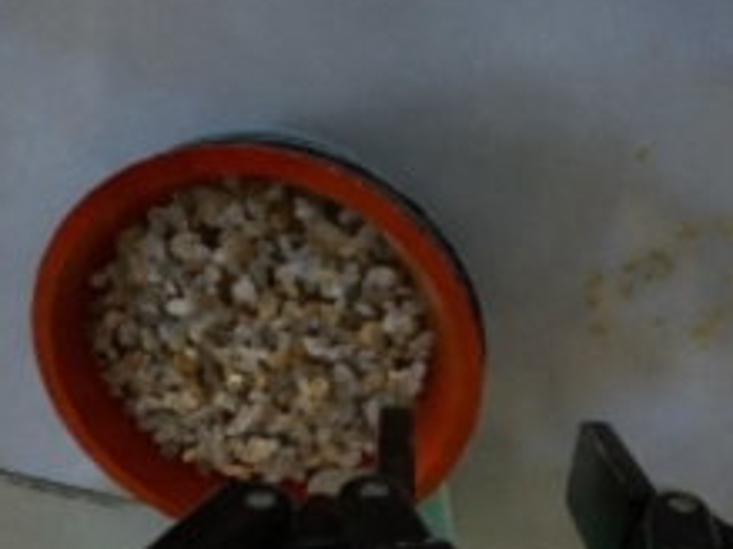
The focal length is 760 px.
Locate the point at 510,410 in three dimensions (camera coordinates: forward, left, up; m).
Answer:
(0.271, -0.053, -0.049)

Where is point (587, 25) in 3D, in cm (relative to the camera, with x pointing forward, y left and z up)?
(21.5, -6.6, 7.6)

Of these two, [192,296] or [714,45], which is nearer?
[192,296]

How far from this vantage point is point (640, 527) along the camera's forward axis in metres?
0.126

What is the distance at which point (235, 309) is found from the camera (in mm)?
195

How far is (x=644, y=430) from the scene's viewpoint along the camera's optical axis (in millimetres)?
277

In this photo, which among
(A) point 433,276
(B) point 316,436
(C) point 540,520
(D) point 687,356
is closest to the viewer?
(A) point 433,276

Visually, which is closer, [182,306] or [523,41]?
[182,306]

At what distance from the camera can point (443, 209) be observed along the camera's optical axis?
0.239 m

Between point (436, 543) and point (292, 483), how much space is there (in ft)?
0.419

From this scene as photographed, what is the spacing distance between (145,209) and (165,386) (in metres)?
0.050

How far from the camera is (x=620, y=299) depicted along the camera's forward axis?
0.828 feet

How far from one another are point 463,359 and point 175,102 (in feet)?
0.387

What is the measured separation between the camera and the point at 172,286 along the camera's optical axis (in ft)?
0.619

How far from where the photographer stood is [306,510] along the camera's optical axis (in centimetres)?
12.2

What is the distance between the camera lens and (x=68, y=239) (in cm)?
17.0

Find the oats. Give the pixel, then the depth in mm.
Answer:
(249,272), 193 mm

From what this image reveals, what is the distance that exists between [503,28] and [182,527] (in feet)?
0.562
